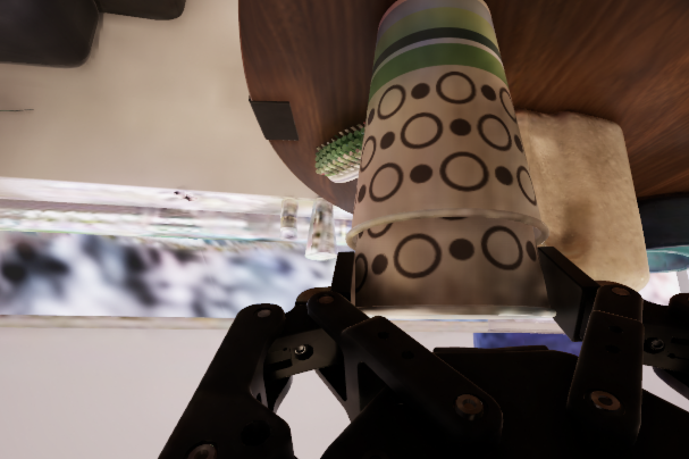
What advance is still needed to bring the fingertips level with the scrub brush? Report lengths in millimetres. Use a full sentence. The forward offset of the scrub brush from the gripper's fingertips along the gripper's pointing direction is 133 mm.
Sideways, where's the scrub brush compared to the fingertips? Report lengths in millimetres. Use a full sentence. For the fingers to line up with the scrub brush, the hand should shift 54 mm to the left.
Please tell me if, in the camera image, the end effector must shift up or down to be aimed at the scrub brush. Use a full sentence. Judging by the wrist camera, the tool tip reaches alignment with the scrub brush by moving up.
